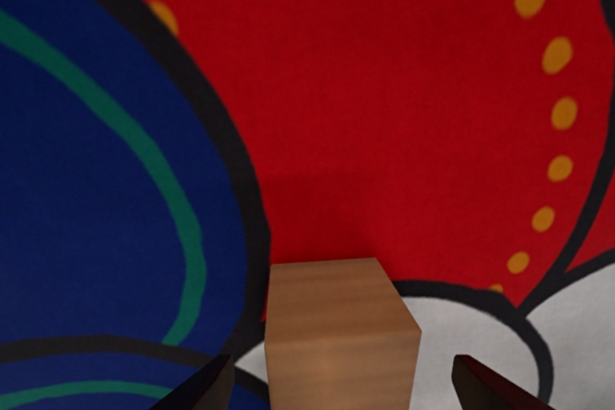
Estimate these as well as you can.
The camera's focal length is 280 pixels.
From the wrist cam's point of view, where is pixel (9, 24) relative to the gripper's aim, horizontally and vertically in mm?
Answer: 102 mm to the left, 105 mm up
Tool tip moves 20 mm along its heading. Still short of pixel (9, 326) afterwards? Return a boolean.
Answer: true
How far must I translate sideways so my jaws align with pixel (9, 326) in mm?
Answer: 146 mm to the left
